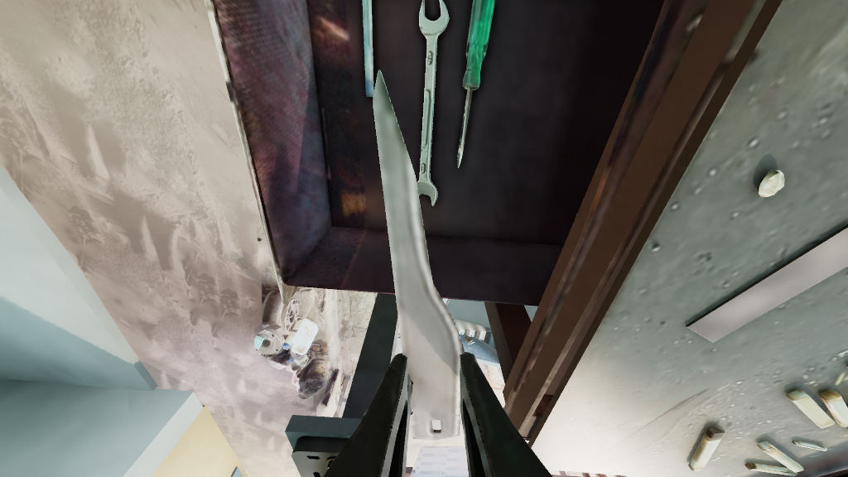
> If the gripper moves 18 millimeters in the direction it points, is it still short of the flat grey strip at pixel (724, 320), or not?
Yes
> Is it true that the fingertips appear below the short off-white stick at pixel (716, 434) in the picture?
No
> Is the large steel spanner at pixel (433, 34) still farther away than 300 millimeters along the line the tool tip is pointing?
No
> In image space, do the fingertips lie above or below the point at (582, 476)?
Above
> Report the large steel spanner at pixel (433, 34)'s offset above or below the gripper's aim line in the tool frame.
Up 153 millimeters
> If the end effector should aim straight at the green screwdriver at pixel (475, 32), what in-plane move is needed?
Right 41 millimeters, then up 151 millimeters
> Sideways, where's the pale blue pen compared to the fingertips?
Left 64 millimeters
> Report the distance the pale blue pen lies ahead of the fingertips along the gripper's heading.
241 millimeters
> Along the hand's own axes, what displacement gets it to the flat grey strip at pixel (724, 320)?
Right 155 millimeters, then down 12 millimeters, then forward 36 millimeters
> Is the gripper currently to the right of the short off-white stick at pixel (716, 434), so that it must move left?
No
